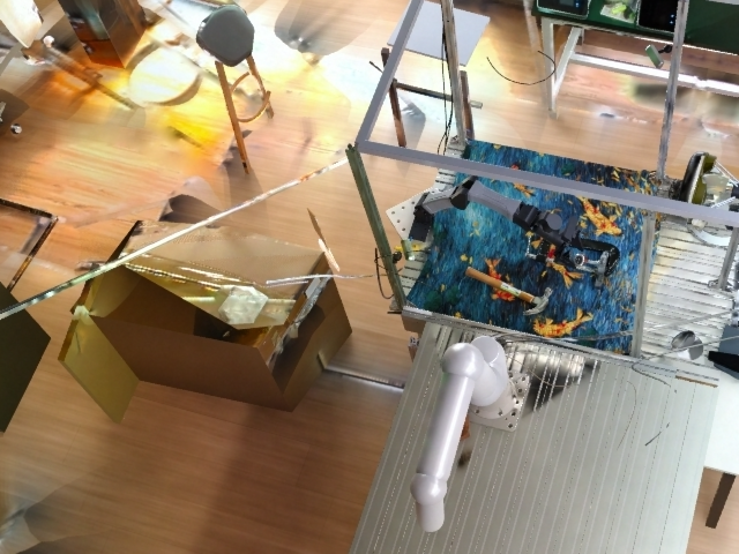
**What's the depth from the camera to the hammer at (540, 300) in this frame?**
4.23 m

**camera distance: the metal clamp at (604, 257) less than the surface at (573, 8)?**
yes

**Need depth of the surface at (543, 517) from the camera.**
3.81 m

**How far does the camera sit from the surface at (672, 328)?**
4.14 m

